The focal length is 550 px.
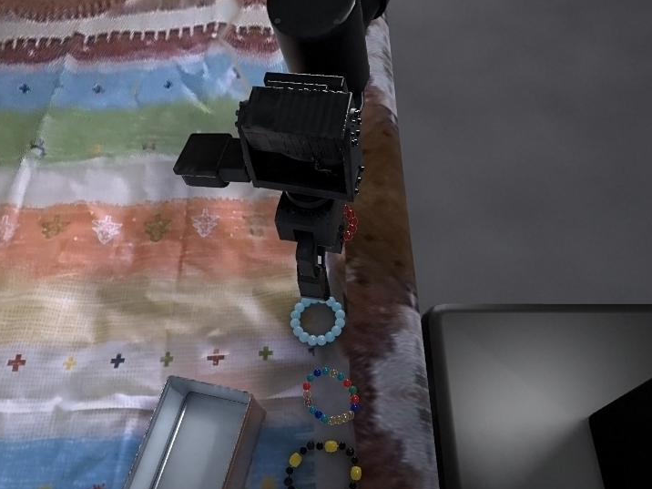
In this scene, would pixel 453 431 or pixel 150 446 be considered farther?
pixel 453 431

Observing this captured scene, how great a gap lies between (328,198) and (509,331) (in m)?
0.624

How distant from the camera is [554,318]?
100.6 cm

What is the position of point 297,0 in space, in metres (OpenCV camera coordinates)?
(-0.023, -0.195, 0.437)

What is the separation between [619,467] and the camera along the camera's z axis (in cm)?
81.3

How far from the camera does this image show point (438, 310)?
1019 mm

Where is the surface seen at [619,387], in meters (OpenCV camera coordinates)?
(0.501, 0.244, 0.940)

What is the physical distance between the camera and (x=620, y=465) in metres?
0.811

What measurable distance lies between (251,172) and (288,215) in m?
0.054

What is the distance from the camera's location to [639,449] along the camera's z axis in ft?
2.497

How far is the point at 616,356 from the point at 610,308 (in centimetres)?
9.7

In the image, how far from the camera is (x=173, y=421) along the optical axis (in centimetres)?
64.4

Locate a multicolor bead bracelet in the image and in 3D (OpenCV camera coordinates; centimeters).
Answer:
(312,409), at (-1.5, 18.9, 63.1)

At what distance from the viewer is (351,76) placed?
1.623ft

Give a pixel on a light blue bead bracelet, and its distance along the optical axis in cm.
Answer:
(322,340), 67.4 cm

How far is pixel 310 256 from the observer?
54.0 centimetres

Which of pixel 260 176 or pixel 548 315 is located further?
pixel 548 315

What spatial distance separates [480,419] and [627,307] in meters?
0.369

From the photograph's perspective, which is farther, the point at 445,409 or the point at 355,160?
the point at 445,409
